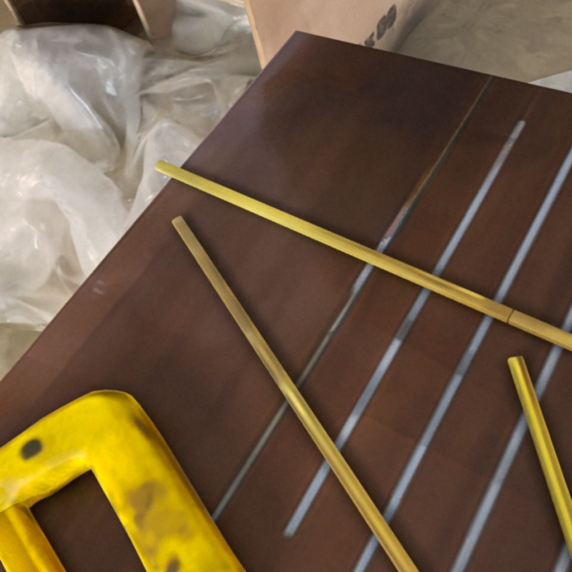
the spot at (366, 431) depth from viewpoint:
29.2 centimetres
the long yellow strip at (548, 333) distance from lens:
29.5 centimetres
distance from camera to the yellow rod at (349, 476):
27.8 centimetres
straight-line distance the yellow rod at (349, 476) to the spot at (457, 482):
4.7 centimetres
camera range gap the spot at (243, 149) over the spot at (382, 528):
14.5 centimetres
